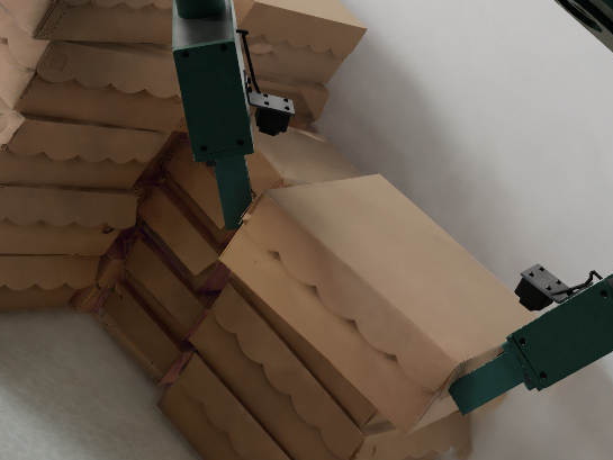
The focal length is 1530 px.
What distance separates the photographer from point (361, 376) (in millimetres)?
1142

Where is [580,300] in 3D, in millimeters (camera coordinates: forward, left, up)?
(998, -180, -46)

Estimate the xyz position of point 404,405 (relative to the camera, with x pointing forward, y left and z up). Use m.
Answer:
(1.125, -0.072, -0.129)

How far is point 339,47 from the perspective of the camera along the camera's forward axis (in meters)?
1.566

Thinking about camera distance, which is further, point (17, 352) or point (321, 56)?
point (321, 56)

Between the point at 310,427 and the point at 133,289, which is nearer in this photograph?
the point at 310,427

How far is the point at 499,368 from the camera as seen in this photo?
1084 mm

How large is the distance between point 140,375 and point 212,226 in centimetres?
16.6

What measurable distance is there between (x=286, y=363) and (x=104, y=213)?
0.222 meters

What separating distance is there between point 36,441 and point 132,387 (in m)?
0.182

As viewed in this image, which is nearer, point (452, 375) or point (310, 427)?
point (452, 375)

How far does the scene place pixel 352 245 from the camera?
1169 millimetres

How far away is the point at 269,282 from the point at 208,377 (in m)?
0.295

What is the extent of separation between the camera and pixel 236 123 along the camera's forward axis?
43.00 inches

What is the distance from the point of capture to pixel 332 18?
5.016 feet

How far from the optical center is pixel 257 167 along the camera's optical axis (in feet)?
4.707

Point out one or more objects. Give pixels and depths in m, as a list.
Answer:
- small box (198, 260): 1.471 m

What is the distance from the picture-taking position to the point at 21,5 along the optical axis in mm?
1209
